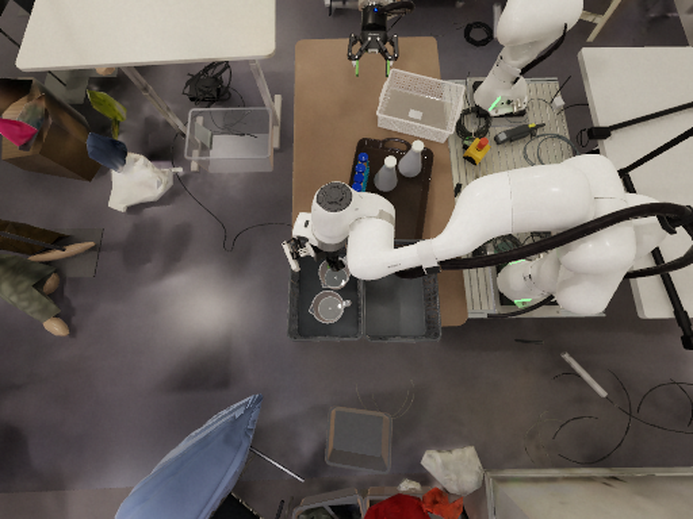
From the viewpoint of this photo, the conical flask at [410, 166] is 99.8 cm away.
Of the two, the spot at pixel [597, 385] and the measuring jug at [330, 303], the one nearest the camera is the measuring jug at [330, 303].
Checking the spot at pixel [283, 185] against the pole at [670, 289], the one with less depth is the pole at [670, 289].
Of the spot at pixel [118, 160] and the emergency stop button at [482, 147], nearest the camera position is the emergency stop button at [482, 147].
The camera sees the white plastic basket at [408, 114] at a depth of 111.8 cm.
